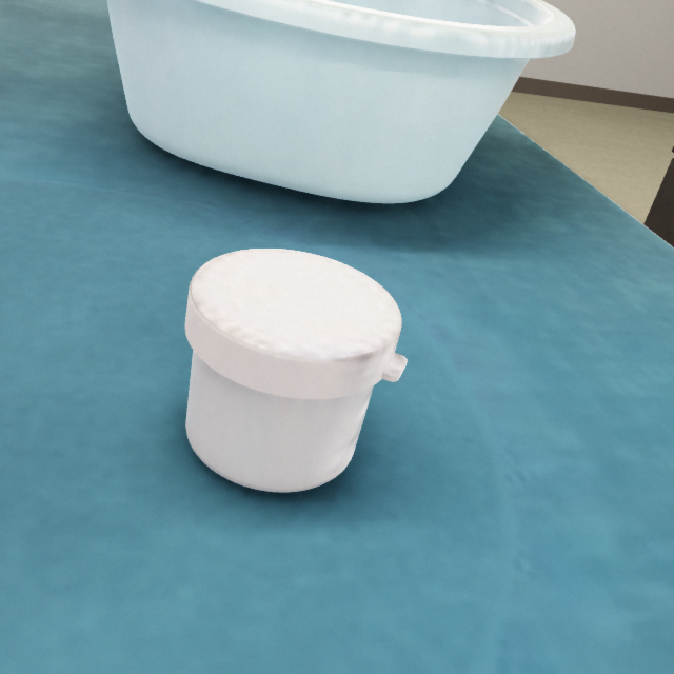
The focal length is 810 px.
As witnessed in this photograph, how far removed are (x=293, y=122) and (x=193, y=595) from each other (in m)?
0.232

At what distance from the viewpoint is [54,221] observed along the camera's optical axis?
1.038 ft

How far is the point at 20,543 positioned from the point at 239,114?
0.229 meters

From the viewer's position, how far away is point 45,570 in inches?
7.00

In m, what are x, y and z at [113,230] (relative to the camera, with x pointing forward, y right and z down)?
(0.320, -0.089, -0.043)

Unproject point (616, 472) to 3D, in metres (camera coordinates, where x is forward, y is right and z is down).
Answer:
(0.251, 0.087, 0.042)

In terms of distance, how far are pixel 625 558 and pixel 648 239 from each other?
259 mm

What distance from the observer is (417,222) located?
390mm

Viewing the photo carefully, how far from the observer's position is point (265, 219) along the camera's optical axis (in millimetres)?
358

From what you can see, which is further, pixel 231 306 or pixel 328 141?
pixel 328 141

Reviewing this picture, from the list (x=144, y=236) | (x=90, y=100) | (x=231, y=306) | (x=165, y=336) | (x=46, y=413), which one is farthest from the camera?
(x=90, y=100)

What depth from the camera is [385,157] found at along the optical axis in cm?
36.9

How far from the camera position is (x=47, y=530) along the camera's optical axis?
187 mm

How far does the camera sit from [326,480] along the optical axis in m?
0.216

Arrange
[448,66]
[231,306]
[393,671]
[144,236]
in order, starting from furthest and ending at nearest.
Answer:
[448,66] > [144,236] > [231,306] > [393,671]

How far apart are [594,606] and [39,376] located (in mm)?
164

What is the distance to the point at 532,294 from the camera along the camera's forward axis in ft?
1.139

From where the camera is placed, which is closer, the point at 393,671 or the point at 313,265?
the point at 393,671

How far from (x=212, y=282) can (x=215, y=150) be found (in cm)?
18.9

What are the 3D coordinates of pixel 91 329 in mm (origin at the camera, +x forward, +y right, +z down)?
(259, -79, -3)

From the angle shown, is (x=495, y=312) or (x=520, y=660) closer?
(x=520, y=660)

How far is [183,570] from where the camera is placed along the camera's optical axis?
0.608 ft

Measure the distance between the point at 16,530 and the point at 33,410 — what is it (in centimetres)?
4.4
